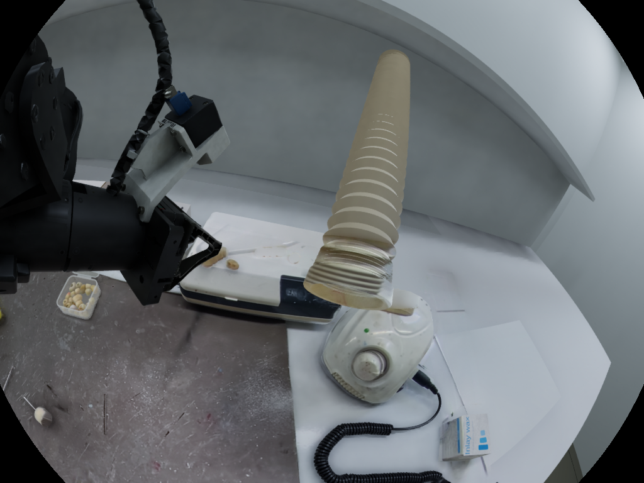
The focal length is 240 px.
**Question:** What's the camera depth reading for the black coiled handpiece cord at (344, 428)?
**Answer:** 20.5 centimeters.

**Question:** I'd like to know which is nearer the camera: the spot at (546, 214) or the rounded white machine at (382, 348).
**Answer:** The rounded white machine at (382, 348).

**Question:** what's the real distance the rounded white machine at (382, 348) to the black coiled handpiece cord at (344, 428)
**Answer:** 10.0 centimeters.

